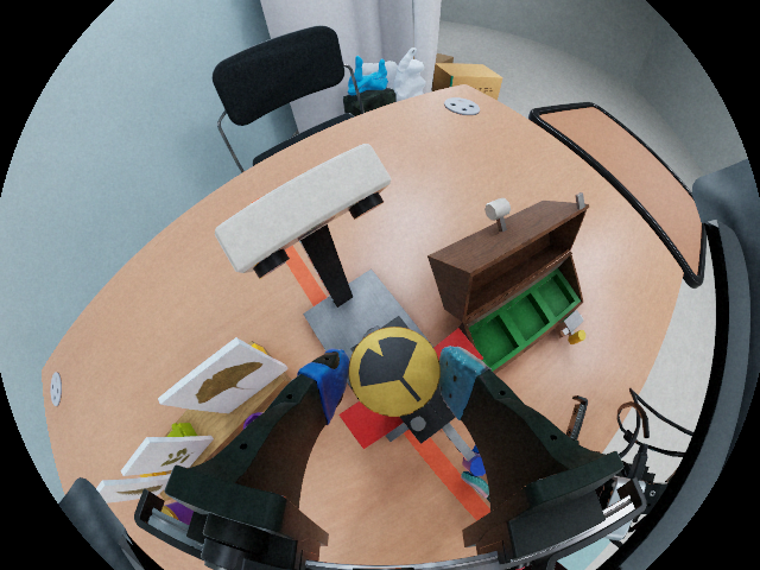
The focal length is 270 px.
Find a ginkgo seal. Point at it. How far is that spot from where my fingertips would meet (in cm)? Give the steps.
Where the fingertips would meet: pixel (394, 354), depth ≈ 11.8 cm
Ginkgo seal: pixel (390, 356), depth ≈ 11.4 cm
Ahead = object depth - fingertip depth = 11.4 - 11.8 = -0.4 cm
Right of the fingertips ≈ -0.2 cm
Down from the fingertips ≈ 0.0 cm
Straight-line distance = sqrt(ahead^2 + right^2 + down^2) = sqrt((-0.4)^2 + (-0.2)^2 + 0.0^2) = 0.4 cm
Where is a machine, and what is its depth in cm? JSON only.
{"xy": [344, 311], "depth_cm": 29.6}
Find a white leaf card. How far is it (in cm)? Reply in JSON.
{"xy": [152, 461], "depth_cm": 14.3}
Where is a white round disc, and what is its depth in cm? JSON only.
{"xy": [453, 106], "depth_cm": 48.9}
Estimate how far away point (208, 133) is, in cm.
87.0
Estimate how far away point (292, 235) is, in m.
0.137
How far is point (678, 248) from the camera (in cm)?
32.9
